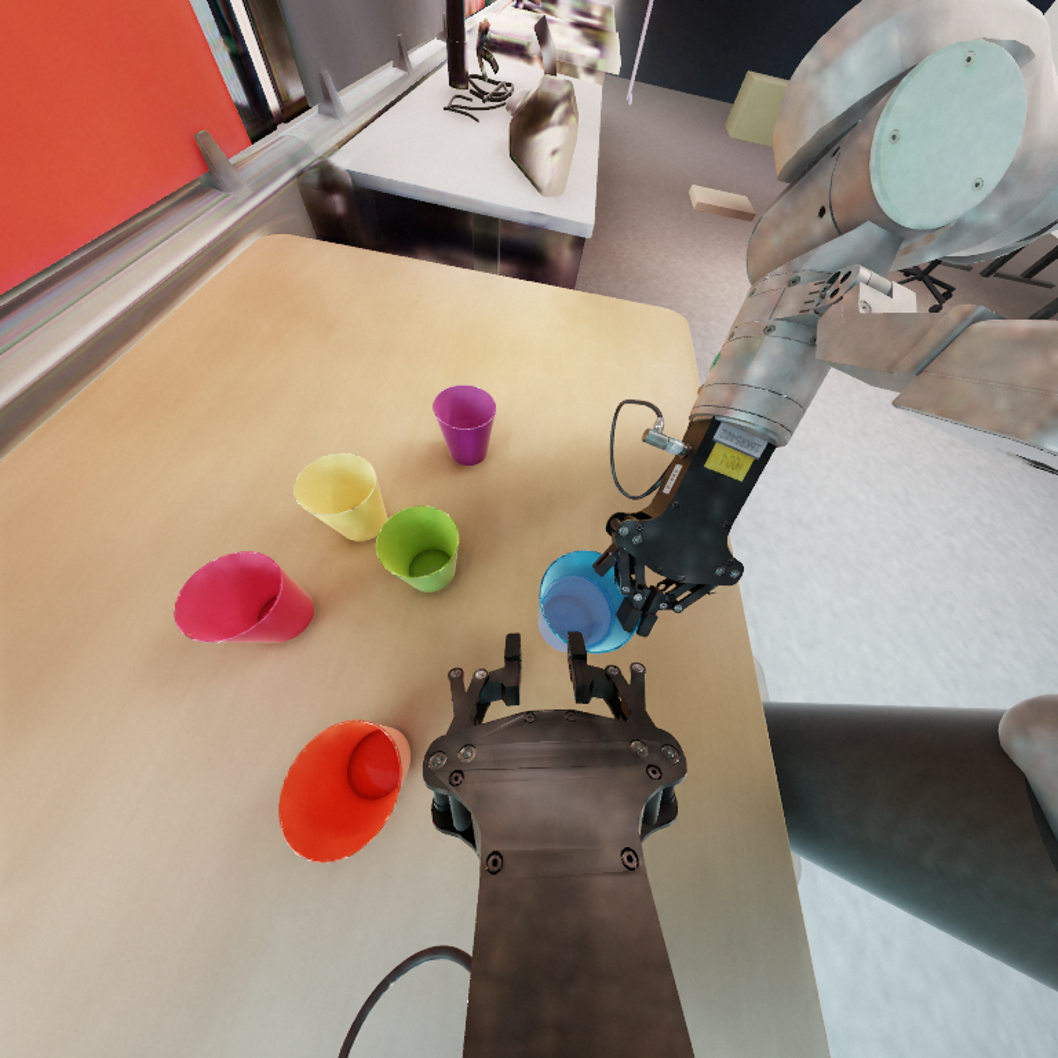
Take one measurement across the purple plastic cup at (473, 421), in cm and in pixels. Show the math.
Actual size: about 7.0 cm
Opposite edges: (442, 433), (495, 413)
Size in the image = sqrt((495 - 442)^2 + (433 - 413)^2) = 57 px
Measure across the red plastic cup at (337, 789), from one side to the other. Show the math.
Actual size: about 7.5 cm
Opposite edges: (288, 771), (392, 809)
Size in the image = sqrt((392 - 288)^2 + (809 - 771)^2) = 111 px
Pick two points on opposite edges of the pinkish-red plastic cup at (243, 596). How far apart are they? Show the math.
Actual size: about 7.6 cm
Opposite edges: (243, 551), (243, 641)
Size in the image = 641 - 551 = 90 px
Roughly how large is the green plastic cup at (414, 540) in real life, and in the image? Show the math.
Actual size: about 7.9 cm
Opposite edges: (385, 522), (455, 566)
Size in the image = sqrt((455 - 385)^2 + (566 - 522)^2) = 83 px
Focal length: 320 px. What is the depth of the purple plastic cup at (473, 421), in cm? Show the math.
Distance = focal length * actual size / size in the image = 320 * 7.0 / 57 = 39.3 cm
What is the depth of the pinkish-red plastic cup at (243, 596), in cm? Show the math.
Distance = focal length * actual size / size in the image = 320 * 7.6 / 90 = 27.0 cm
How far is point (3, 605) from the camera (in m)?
0.30
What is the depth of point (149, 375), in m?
0.45
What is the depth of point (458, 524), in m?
0.40
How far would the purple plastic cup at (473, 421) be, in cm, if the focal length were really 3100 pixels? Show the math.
Distance = focal length * actual size / size in the image = 3100 * 7.0 / 57 = 380.7 cm
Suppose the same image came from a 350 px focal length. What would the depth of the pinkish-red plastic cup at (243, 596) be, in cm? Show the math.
Distance = focal length * actual size / size in the image = 350 * 7.6 / 90 = 29.6 cm
